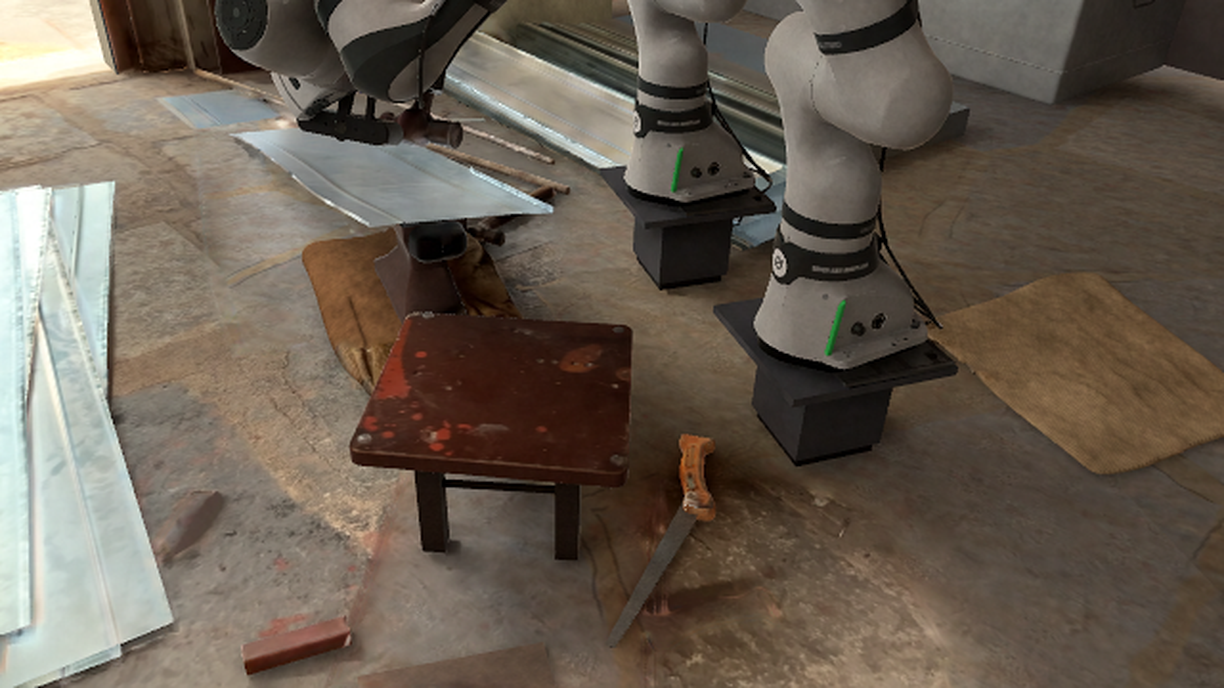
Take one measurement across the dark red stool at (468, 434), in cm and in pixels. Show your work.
Physical size ≈ 29.3 cm
Endpoints: (355, 427), (628, 444)
Apparent size = √((628 − 355)² + (444 − 427)²) = 274 px
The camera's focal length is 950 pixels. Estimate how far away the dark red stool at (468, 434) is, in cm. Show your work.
Distance = focal length × physical size ÷ apparent size = 950 × 29.3 ÷ 274 = 101.6 cm
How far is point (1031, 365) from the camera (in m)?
1.51
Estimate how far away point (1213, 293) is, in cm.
175.9
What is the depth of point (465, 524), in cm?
118.6
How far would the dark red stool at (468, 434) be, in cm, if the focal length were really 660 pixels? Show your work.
Distance = focal length × physical size ÷ apparent size = 660 × 29.3 ÷ 274 = 70.6 cm
